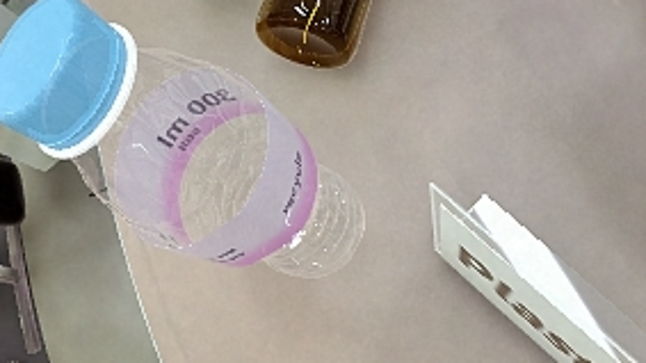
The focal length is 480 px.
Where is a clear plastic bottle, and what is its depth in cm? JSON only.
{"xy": [256, 199], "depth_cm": 12.1}
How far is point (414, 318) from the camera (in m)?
0.203
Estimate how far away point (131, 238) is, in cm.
25.8
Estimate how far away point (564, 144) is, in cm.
21.2
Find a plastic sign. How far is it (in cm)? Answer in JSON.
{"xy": [553, 302], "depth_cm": 12.6}
